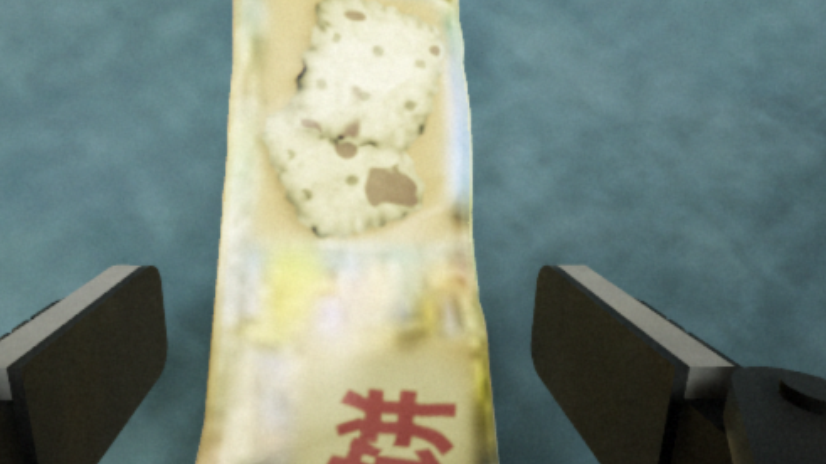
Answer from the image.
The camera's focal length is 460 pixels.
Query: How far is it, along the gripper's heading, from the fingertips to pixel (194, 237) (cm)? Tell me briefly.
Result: About 4.9 centimetres, forward only.
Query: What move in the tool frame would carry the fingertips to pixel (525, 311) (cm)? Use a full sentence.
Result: The gripper should go 5.0 centimetres right, 1.8 centimetres down and 3.8 centimetres forward.
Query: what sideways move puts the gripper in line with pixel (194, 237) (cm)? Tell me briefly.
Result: Approximately 4.6 centimetres left.
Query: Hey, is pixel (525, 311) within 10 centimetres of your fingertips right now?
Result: yes
